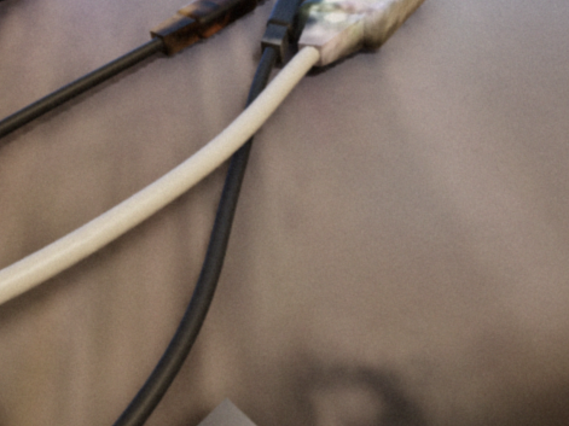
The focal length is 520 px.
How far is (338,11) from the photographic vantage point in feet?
0.45

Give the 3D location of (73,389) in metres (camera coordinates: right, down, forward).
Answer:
(-0.036, 0.030, 0.087)

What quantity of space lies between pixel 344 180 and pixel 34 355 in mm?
69

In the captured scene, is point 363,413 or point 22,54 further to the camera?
point 22,54

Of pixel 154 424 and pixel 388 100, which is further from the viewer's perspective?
pixel 388 100

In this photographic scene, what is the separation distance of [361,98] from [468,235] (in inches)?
1.86

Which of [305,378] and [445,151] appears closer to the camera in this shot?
[305,378]

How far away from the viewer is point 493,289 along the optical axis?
0.307 feet

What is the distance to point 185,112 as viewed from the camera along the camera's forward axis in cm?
13.3

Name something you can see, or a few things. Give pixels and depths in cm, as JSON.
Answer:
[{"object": "white cable", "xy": [324, 16], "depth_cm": 13.7}]

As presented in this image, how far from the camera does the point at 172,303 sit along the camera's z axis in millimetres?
96

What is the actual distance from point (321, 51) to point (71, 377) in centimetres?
9.4

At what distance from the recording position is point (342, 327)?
91 millimetres

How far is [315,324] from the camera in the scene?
0.09 metres

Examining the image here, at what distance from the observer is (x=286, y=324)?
92mm

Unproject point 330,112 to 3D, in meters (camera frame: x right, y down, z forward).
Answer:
(0.011, -0.025, 0.128)

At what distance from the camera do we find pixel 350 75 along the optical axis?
0.452 feet
